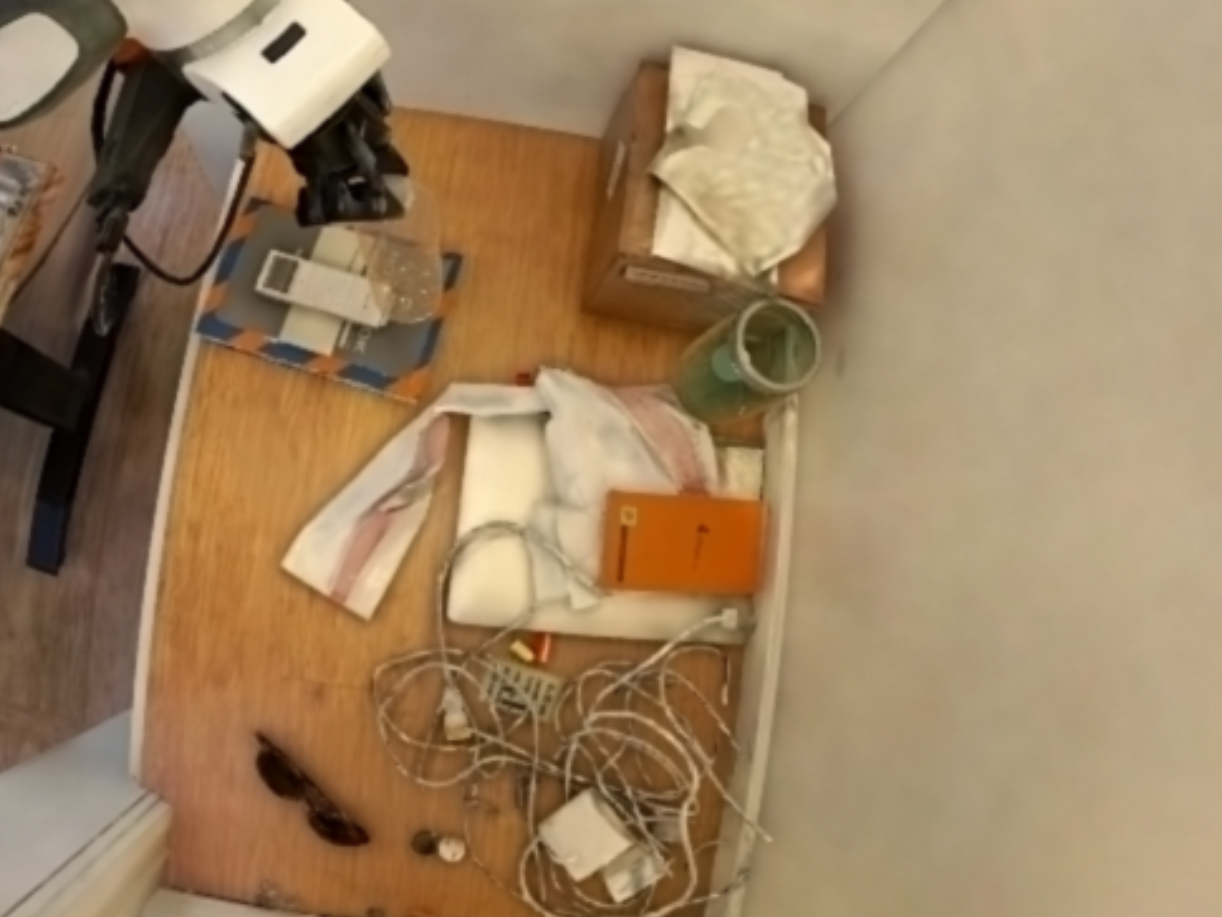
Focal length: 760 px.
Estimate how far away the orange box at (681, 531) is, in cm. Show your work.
Real size ≈ 9.4 cm
Endpoints: (678, 590), (684, 495)
Size in the image = √((684 - 678)² + (590 - 495)²) = 95 px
Distance = focal length × real size / size in the image = 760 × 9.4 / 95 = 75.2 cm
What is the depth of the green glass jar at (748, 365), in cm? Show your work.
Real size ≈ 9.2 cm
Endpoints: (721, 320), (773, 406)
Size in the image = √((773 - 721)² + (406 - 320)²) = 100 px
Distance = focal length × real size / size in the image = 760 × 9.2 / 100 = 69.9 cm
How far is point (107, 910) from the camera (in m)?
0.434
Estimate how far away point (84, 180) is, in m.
1.485
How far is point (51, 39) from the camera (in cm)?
23.7
